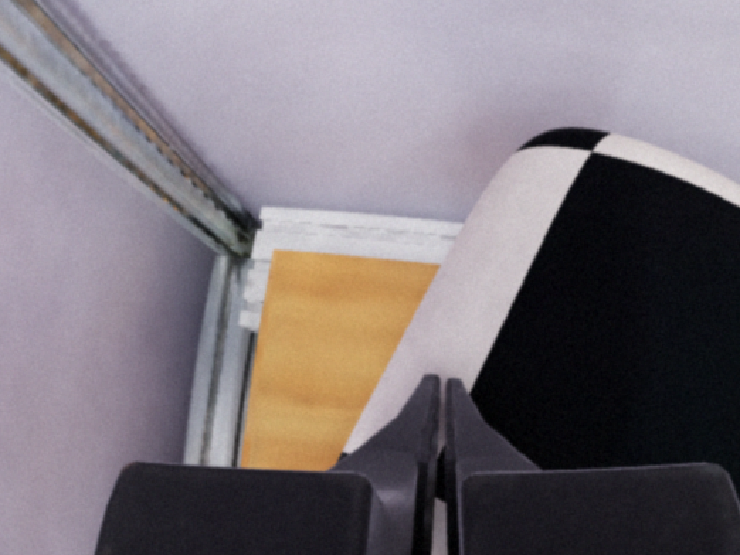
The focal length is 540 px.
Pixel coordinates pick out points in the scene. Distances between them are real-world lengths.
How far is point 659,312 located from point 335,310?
0.241 metres

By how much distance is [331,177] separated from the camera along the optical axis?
343mm

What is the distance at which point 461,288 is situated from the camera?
0.169 metres

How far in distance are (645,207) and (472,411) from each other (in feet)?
0.301

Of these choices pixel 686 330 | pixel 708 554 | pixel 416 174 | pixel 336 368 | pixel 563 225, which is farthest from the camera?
pixel 336 368

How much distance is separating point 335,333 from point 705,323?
248 mm

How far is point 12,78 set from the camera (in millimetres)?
187

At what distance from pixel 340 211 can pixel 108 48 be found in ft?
0.673

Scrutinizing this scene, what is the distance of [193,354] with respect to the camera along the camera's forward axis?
0.413m

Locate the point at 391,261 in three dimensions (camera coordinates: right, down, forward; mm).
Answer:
(14, -11, 358)

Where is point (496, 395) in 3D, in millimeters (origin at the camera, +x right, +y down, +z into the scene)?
(36, 33, 147)

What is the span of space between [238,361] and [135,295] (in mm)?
104

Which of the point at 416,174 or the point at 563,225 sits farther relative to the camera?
the point at 416,174

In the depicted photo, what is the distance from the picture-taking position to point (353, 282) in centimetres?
35.8

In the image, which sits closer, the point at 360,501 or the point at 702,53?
the point at 360,501

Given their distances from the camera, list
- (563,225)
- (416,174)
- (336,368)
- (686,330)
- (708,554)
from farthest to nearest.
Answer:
(336,368)
(416,174)
(563,225)
(686,330)
(708,554)

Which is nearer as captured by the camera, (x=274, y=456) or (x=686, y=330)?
(x=686, y=330)

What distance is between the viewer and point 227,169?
349 millimetres

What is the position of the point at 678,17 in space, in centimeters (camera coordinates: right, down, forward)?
(10.1, -9.4, 15.1)

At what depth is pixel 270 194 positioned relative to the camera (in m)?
0.385

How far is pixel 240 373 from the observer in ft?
1.305

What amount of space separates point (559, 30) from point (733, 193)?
85 millimetres

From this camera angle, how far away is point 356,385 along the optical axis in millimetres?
340
